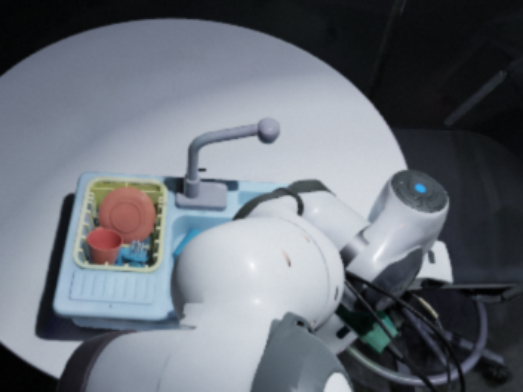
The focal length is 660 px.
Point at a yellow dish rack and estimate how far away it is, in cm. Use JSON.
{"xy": [98, 190], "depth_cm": 111.4}
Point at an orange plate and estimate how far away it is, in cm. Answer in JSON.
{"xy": [135, 210], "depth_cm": 110.3}
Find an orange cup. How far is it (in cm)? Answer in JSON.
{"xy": [97, 240], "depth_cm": 108.7}
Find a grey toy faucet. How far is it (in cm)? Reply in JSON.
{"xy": [217, 198], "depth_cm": 109.5}
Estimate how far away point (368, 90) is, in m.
2.249
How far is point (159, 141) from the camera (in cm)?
132.8
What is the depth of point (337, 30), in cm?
200.4
